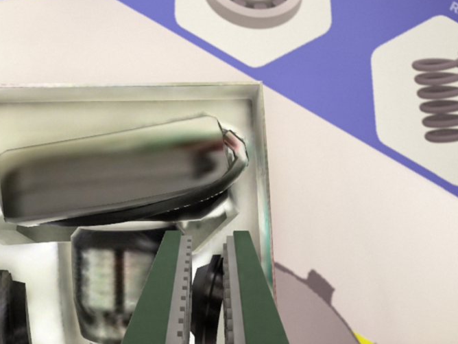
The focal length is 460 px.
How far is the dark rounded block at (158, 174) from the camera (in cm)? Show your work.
True span ≈ 7.6 cm
Endpoints: (0, 202), (248, 159)
Apparent span = √((248 − 0)² + (202 − 159)²) = 252 px
Depth = focal length × true span ÷ apparent span = 460 × 7.6 ÷ 252 = 13.9 cm
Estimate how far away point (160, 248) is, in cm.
12.4
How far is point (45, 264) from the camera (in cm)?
13.8
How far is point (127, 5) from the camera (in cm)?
20.5
